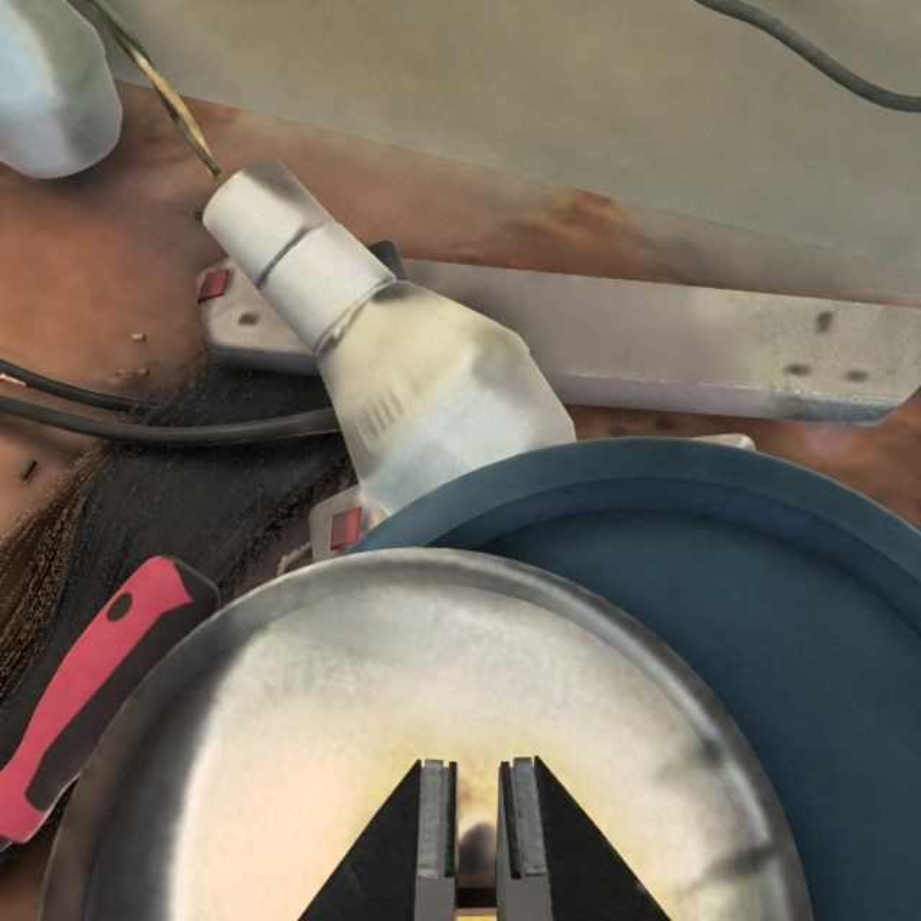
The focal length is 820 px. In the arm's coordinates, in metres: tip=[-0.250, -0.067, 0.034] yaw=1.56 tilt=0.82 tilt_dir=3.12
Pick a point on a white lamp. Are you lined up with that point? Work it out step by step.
White lamp: at (438, 364)
Spot straight below the gripper: (474, 836)
Offset right in the picture ≈ -0.008 m
Offset up in the picture ≈ 0.122 m
Picture right, in the arm's axes = (cos(yaw), sin(yaw)) = (cos(1.56), sin(1.56)) = (0.011, 1.000)
Picture up, in the arm's axes = (-sin(yaw), cos(yaw)) = (-1.000, 0.011)
Move = offset right × picture right + offset up × picture up = -0.008 × (0.011, 1.000) + 0.122 × (-1.000, 0.011) = (-0.122, -0.007) m
New position = tip + move = (-0.250, -0.067) + (-0.122, -0.007) = (-0.372, -0.074) m
Distance to move = √((-0.122)² + (-0.007)²) = 0.122 m
Lined up (within 0.02 m)? 0.122 ≥ 0.02, so no
